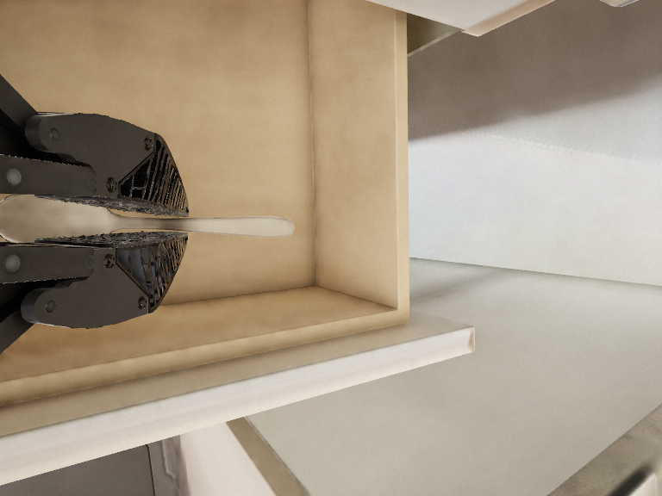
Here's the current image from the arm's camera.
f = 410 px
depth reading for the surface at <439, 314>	50 cm
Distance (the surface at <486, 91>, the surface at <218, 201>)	55 cm
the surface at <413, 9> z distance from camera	20 cm
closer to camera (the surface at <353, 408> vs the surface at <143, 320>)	the surface at <143, 320>
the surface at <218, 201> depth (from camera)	29 cm
